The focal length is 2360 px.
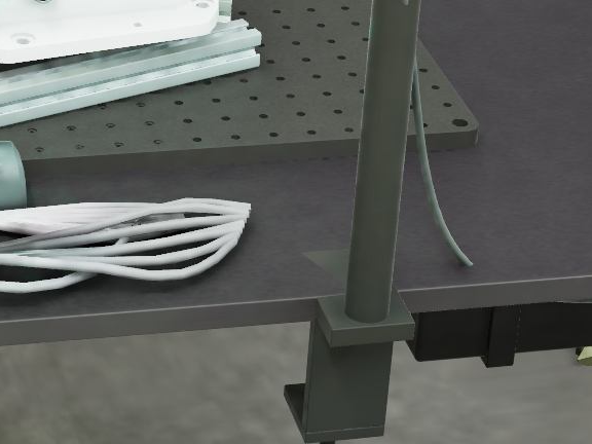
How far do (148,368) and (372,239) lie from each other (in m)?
1.71

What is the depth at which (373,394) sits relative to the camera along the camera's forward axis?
1425 mm

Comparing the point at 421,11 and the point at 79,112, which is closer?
the point at 79,112

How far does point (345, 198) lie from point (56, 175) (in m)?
0.18

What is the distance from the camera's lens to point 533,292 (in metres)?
1.42

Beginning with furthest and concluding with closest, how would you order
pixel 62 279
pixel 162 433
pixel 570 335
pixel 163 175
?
pixel 162 433 > pixel 570 335 > pixel 163 175 > pixel 62 279

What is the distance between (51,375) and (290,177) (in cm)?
152.8

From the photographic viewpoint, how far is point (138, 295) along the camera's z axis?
136.4 centimetres

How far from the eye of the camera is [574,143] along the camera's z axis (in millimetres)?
1571

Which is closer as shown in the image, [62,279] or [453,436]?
[62,279]

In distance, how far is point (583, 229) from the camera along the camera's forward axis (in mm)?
1473

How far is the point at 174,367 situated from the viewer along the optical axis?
3.02 m

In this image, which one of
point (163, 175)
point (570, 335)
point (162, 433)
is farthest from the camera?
point (162, 433)

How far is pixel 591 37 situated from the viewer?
1.71 meters

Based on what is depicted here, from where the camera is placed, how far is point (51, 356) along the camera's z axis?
3.02 m

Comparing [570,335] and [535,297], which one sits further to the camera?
[570,335]

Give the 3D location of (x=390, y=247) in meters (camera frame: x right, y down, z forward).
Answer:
(0.053, 0.014, 1.339)

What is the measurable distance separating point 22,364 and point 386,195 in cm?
173.6

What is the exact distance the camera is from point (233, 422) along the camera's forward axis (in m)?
2.92

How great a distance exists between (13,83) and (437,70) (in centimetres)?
30.2

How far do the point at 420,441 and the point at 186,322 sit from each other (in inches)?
62.59

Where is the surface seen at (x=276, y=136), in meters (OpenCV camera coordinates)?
(-0.012, -0.055, 1.521)

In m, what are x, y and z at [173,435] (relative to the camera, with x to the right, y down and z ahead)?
(-0.150, 0.261, 2.891)
